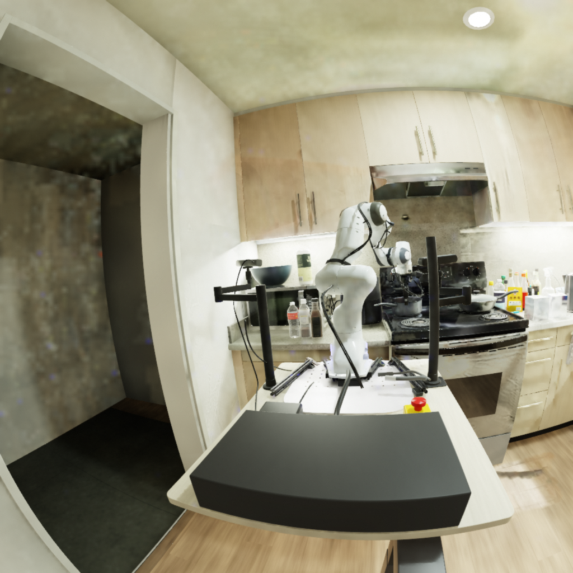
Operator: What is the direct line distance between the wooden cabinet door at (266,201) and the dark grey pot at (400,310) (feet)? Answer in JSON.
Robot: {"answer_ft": 3.5}
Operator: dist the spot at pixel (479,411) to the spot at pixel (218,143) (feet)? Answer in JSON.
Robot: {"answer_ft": 6.9}
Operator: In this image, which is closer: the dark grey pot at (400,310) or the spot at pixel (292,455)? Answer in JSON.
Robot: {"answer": "spot at pixel (292,455)"}
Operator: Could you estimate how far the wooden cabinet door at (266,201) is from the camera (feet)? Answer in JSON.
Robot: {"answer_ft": 5.7}
